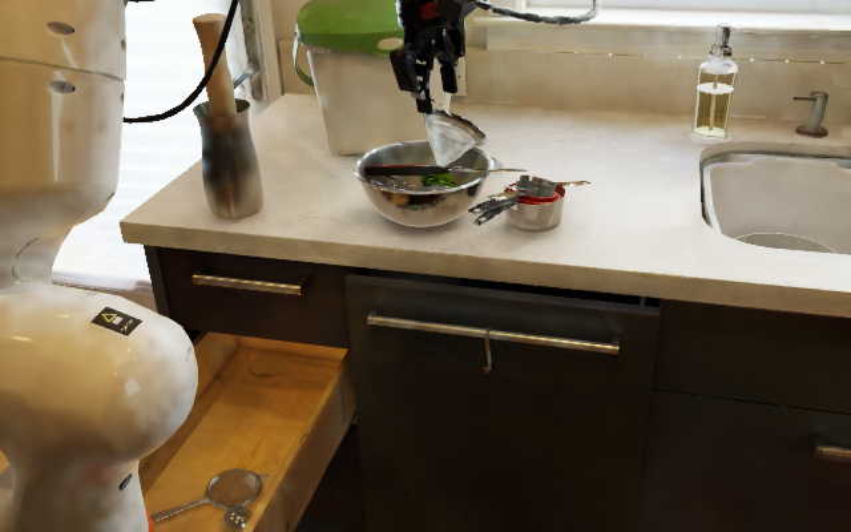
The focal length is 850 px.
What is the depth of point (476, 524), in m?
1.315
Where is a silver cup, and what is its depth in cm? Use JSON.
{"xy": [222, 172], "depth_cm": 120.1}
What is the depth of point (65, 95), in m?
0.517
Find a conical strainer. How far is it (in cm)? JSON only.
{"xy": [443, 144], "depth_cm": 120.2}
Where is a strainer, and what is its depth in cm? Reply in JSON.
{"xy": [236, 486], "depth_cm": 116.8}
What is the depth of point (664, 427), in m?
1.195
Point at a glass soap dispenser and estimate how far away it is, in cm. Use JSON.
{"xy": [709, 108], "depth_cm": 143.0}
